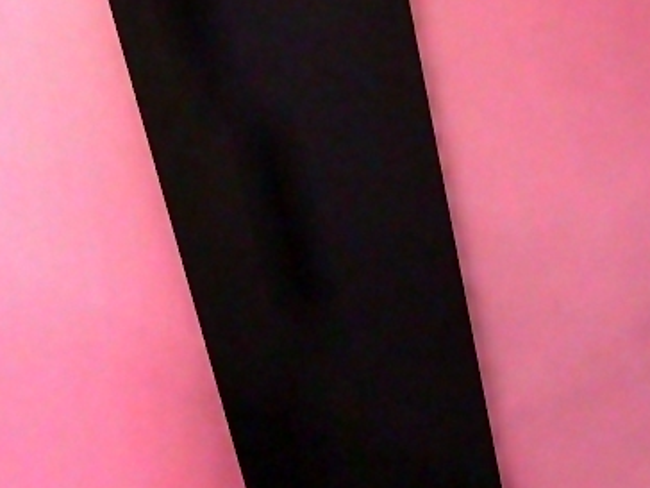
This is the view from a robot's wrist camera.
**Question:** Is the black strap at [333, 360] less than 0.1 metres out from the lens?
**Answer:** Yes.

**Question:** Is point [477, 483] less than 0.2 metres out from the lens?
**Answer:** Yes.

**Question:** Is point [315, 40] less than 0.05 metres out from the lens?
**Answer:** No.

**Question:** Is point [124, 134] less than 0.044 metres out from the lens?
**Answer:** No.

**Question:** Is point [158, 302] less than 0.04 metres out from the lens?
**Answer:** No.

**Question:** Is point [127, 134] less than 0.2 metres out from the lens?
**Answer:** Yes.

